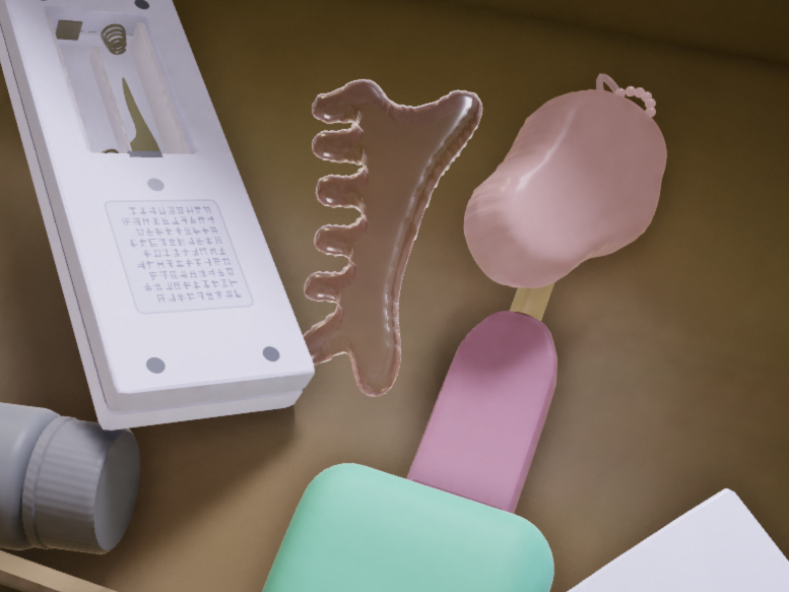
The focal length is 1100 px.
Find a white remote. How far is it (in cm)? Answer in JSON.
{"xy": [138, 290], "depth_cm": 23.2}
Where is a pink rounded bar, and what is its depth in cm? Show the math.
Location: (484, 467)
Endpoints: (440, 388), (544, 423)
Apparent span = sqrt((544 - 440)**2 + (423 - 388)**2) = 110 px
Real span ~ 2.3 cm
Distance from the camera = focal length * real span / apparent span = 1100 * 2.3 / 110 = 23.0 cm
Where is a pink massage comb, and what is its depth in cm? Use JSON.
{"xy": [359, 291], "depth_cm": 25.2}
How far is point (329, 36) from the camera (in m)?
0.299
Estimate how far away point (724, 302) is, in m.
0.249
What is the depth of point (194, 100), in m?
0.275
